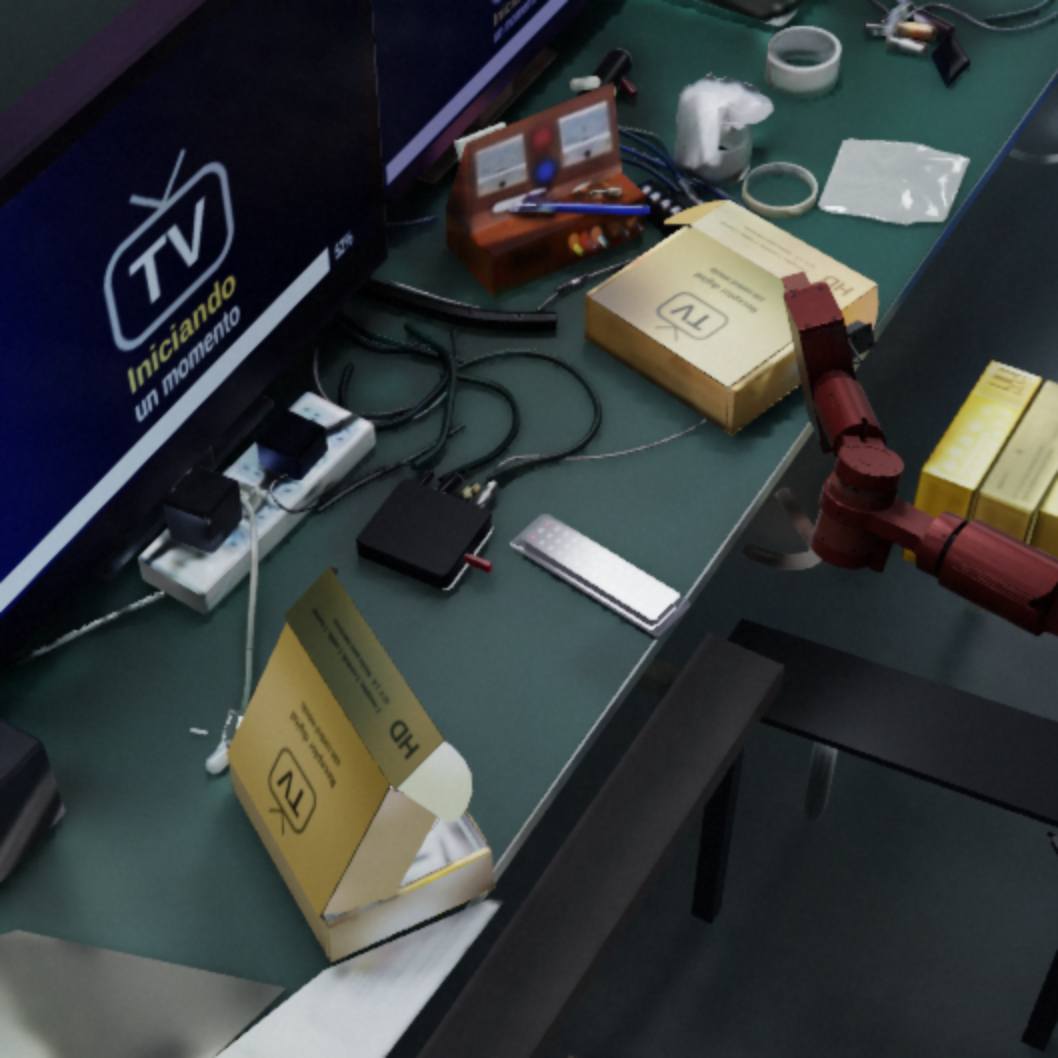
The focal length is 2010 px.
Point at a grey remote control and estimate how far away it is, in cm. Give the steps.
Location: (649, 603)
Endpoints: (528, 528), (675, 620)
Apparent size = √((675 - 528)² + (620 - 528)²) = 173 px
True size ≈ 18.1 cm
Depth = focal length · true size / apparent size = 2010 · 18.1 / 173 = 210.3 cm
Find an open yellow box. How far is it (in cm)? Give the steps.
Location: (331, 755)
Endpoints: (276, 645), (429, 917)
Apparent size = √((429 - 276)² + (917 - 645)²) = 312 px
True size ≈ 27.5 cm
Depth = focal length · true size / apparent size = 2010 · 27.5 / 312 = 177.2 cm
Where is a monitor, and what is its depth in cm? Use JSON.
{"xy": [69, 421], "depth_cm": 184.2}
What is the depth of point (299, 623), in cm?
173.5
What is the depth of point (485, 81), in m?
2.386
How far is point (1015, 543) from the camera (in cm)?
170.8
